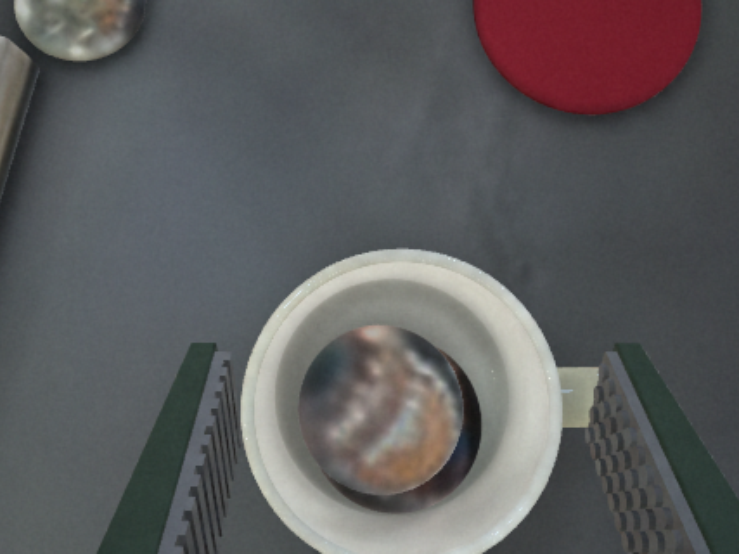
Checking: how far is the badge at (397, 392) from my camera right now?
About 0.249 metres.
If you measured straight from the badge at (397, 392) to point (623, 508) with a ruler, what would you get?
About 0.131 metres.
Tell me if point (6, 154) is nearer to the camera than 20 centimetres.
No.
